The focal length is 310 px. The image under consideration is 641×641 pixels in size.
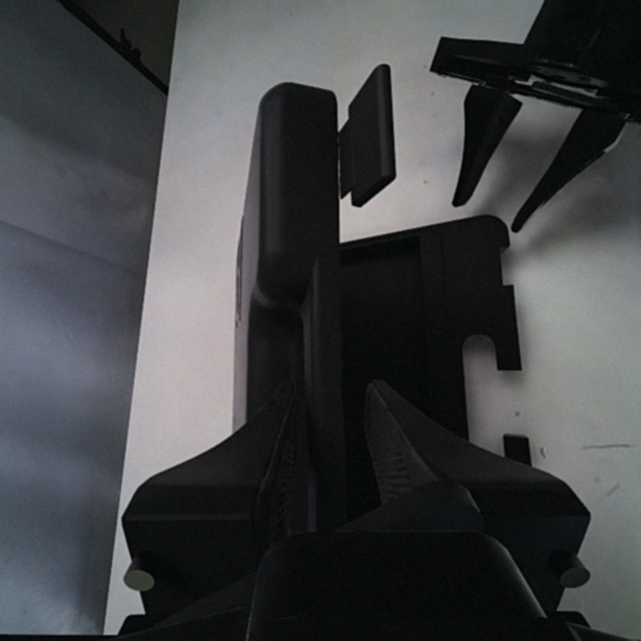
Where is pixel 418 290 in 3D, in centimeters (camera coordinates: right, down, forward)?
(8.5, -2.6, 27.1)

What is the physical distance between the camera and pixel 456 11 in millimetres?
291

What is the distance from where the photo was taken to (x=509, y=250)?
24.9 centimetres

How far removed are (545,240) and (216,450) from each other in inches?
10.81

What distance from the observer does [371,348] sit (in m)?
0.283

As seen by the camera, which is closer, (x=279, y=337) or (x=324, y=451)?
(x=324, y=451)

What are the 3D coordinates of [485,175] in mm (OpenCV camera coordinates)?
(140, -123, 263)

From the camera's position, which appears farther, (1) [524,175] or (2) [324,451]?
(1) [524,175]

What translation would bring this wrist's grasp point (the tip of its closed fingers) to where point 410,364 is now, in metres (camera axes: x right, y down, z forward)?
(0.072, 0.007, 0.147)

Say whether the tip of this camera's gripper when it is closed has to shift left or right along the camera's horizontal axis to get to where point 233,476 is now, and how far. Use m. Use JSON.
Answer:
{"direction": "left", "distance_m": 0.020}

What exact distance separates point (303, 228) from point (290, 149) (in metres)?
0.028

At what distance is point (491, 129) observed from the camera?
0.201 m

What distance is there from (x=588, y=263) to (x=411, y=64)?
249 millimetres

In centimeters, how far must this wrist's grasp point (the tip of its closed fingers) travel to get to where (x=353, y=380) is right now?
17.2

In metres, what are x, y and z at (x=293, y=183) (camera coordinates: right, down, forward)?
(-0.009, -0.046, 0.106)

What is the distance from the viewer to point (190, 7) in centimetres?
48.1

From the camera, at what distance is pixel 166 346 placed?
1.364ft

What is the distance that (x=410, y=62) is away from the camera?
306 millimetres

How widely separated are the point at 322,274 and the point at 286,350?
46 millimetres

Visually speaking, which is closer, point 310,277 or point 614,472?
point 310,277

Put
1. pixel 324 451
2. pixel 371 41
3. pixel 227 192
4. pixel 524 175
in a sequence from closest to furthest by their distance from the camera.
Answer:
1. pixel 324 451
2. pixel 524 175
3. pixel 371 41
4. pixel 227 192

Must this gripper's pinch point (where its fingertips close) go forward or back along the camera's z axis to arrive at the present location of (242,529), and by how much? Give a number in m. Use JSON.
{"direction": "back", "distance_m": 0.074}

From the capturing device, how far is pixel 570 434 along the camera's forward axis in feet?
0.718

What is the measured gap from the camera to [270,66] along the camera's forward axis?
39.0cm

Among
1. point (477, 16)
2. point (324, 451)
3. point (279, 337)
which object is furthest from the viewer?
point (477, 16)

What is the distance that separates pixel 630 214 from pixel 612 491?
18.9 cm

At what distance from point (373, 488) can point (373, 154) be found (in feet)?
0.864
